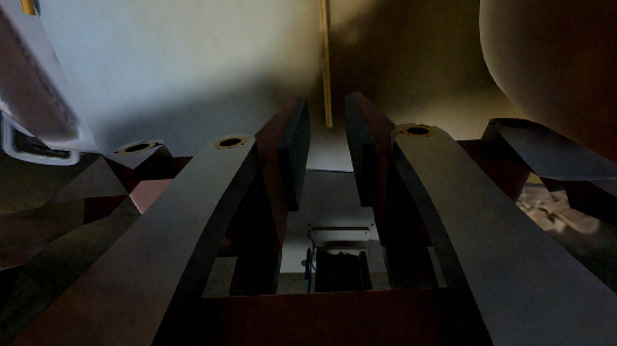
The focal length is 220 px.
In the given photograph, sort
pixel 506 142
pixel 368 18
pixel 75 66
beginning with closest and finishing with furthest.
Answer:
pixel 506 142 → pixel 368 18 → pixel 75 66

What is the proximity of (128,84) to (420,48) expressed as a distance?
164mm

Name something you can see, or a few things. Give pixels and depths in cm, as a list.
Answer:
- short skewer (322, 15): 10.7 cm

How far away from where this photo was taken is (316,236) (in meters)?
0.65

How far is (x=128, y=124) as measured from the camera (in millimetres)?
150

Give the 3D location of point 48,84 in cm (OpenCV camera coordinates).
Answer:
(-15.7, -5.4, 15.4)

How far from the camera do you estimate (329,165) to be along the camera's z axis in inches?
6.00

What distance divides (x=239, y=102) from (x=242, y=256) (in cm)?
10.6

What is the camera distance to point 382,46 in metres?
0.12

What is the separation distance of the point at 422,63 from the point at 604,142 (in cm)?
8.5

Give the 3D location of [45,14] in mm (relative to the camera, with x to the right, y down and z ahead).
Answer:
(-128, -78, 125)

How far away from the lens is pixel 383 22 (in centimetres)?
11.0

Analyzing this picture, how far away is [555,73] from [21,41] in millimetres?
247

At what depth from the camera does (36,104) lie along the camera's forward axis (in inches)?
6.36

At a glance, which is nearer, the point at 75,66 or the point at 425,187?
the point at 425,187

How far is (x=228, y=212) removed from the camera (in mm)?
30

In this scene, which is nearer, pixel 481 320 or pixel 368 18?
pixel 481 320

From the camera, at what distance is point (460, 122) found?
0.424ft
